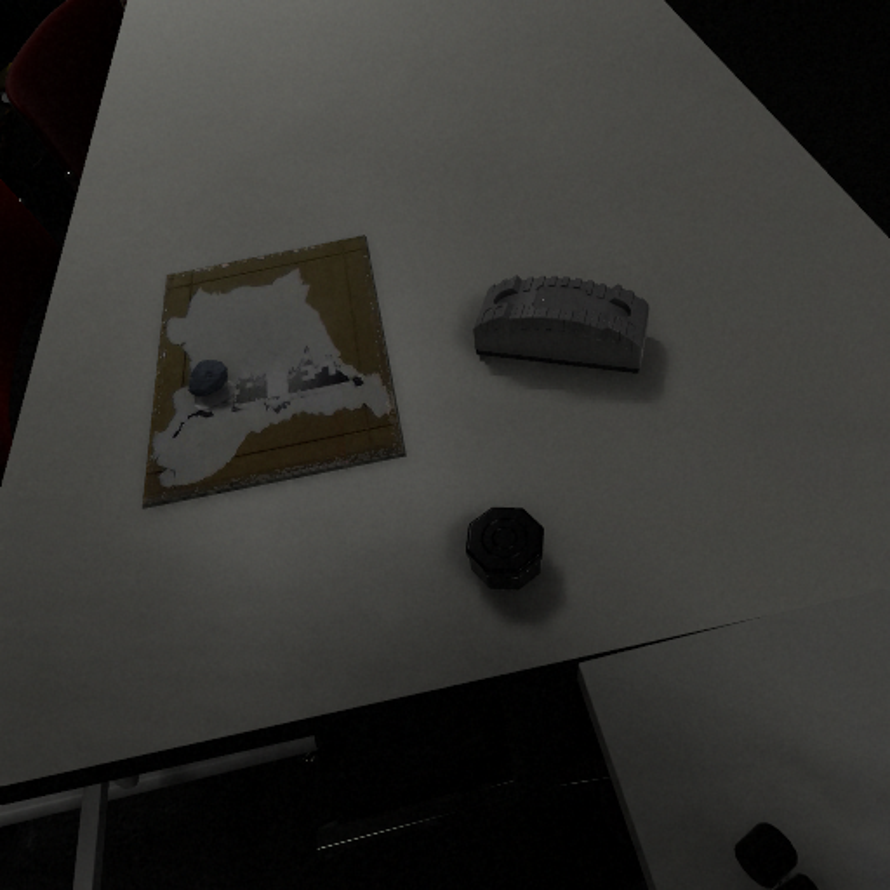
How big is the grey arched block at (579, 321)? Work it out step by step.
Physical span ≈ 13.6 cm
Edges: (480, 310), (646, 330)
Span in the image = √((646 − 480)² + (330 − 310)²) = 167 px
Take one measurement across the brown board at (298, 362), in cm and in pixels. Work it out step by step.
Physical span ≈ 20.7 cm
Edges: (155, 391), (385, 345)
Span in the image = √((385 − 155)² + (391 − 345)²) = 235 px
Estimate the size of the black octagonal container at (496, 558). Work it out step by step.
Physical span ≈ 5.5 cm
Edges: (504, 507), (504, 589)
Span in the image = 589 − 507 = 82 px
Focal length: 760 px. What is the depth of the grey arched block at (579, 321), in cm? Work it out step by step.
Depth = focal length × physical span / span in the image = 760 × 13.6 / 167 = 61.9 cm
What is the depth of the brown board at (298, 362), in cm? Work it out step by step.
Depth = focal length × physical span / span in the image = 760 × 20.7 / 235 = 66.9 cm
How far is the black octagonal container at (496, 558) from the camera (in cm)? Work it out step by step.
Depth = focal length × physical span / span in the image = 760 × 5.5 / 82 = 51.0 cm
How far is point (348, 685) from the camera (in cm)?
47.9
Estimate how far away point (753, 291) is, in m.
0.666
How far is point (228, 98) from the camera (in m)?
1.020
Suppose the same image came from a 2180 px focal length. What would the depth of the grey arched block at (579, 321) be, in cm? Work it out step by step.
Depth = focal length × physical span / span in the image = 2180 × 13.6 / 167 = 177.5 cm
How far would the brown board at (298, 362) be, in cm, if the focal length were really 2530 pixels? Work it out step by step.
Depth = focal length × physical span / span in the image = 2530 × 20.7 / 235 = 222.9 cm
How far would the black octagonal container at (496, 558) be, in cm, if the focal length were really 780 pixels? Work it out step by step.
Depth = focal length × physical span / span in the image = 780 × 5.5 / 82 = 52.3 cm
